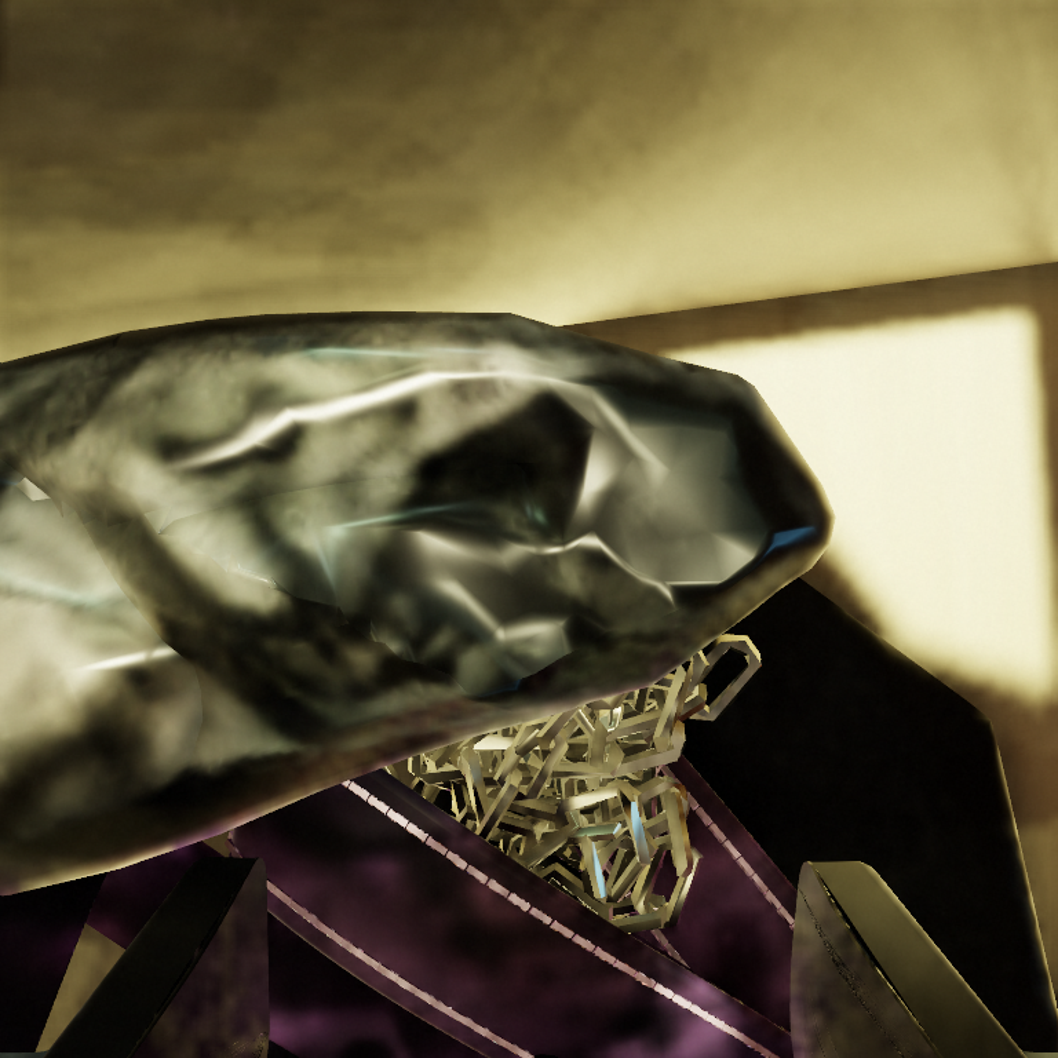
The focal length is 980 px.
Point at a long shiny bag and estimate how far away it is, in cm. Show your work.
Location: (537, 493)
Edges: (318, 312), (429, 751)
Span in pixels = sqrt((429 - 318)^2 + (751 - 312)^2) = 453 px
Real span ≈ 4.5 cm
Depth = focal length * real span / span in pixels = 980 * 4.5 / 453 = 9.7 cm
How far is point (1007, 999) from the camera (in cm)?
17.0
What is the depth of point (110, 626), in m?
0.09
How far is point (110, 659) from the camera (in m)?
0.09
